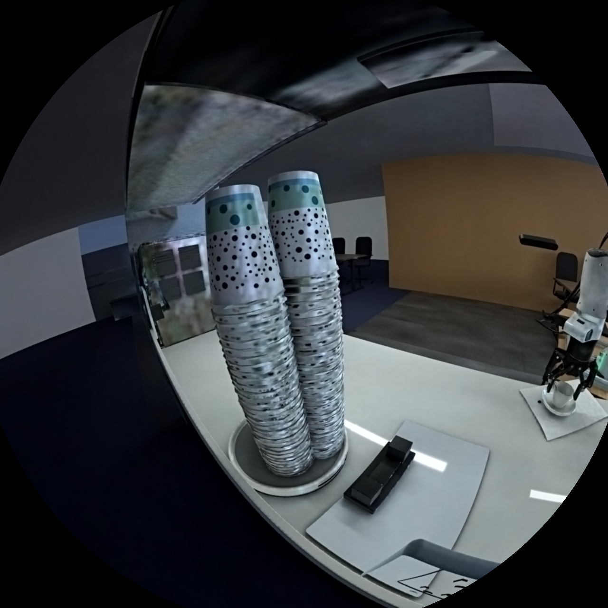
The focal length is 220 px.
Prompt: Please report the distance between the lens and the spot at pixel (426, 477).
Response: Approximately 25.5 cm

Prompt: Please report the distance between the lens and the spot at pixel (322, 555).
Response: Approximately 12.1 cm

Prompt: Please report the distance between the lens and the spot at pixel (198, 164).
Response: Approximately 44.6 cm

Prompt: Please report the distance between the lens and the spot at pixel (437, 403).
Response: Approximately 42.4 cm

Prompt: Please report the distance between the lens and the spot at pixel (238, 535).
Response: Approximately 64.8 cm

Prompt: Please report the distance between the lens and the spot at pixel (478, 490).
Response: Approximately 19.2 cm

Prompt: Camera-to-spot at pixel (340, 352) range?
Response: Approximately 28.9 cm

